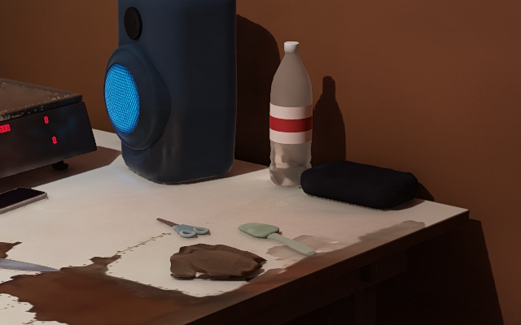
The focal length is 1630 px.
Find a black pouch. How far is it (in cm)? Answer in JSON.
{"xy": [389, 194], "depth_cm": 321.1}
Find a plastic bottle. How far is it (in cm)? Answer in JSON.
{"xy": [289, 146], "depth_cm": 333.9}
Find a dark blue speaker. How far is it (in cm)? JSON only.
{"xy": [196, 95], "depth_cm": 333.8}
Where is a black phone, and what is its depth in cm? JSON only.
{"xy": [26, 198], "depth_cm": 325.4}
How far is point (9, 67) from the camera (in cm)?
401.8
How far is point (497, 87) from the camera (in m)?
3.173
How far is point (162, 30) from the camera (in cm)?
329.0
